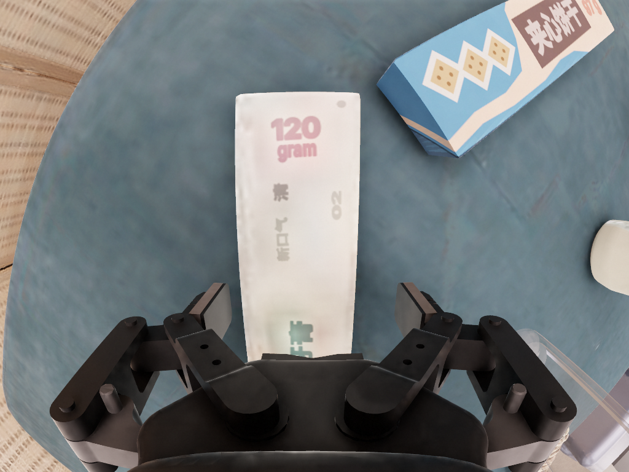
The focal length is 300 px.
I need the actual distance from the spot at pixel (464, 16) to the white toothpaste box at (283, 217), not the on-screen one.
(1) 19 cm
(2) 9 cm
1
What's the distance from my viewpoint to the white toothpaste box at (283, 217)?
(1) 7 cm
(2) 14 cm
2
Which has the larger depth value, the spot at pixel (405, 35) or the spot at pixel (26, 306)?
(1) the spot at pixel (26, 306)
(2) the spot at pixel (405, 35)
1
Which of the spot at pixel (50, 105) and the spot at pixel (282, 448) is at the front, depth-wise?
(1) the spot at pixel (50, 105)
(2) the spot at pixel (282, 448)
2
